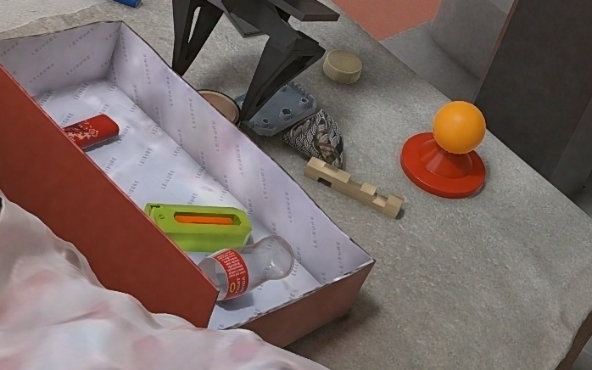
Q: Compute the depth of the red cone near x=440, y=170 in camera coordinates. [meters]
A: 0.975m
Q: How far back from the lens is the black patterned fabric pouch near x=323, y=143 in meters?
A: 0.949m
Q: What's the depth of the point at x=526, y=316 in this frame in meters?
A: 0.903m
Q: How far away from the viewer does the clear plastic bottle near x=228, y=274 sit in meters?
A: 0.804m
